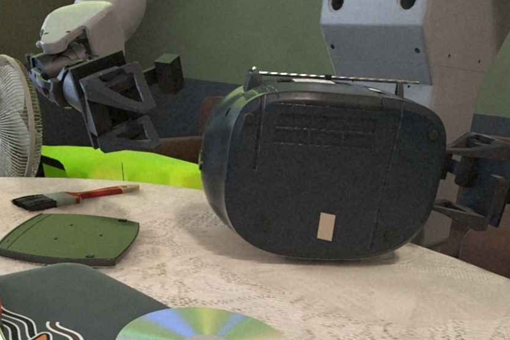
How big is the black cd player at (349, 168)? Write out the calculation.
Real size ≈ 27.1 cm
Edges: (199, 155), (440, 177)
Size in pixels = √((440 - 199)² + (177 - 155)²) = 242 px
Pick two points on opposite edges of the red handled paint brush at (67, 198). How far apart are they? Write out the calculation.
Real size ≈ 18.1 cm
Edges: (15, 205), (133, 191)
Size in pixels = √((133 - 15)² + (205 - 191)²) = 119 px
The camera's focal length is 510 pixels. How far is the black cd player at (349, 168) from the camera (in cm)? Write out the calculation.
Distance from the camera = focal length × real size / size in pixels = 510 × 27.1 / 242 = 57.1 cm
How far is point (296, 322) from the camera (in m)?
0.459
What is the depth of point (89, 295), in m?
0.396
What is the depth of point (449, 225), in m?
0.898
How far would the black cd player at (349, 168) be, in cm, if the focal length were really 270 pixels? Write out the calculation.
Distance from the camera = focal length × real size / size in pixels = 270 × 27.1 / 242 = 30.2 cm
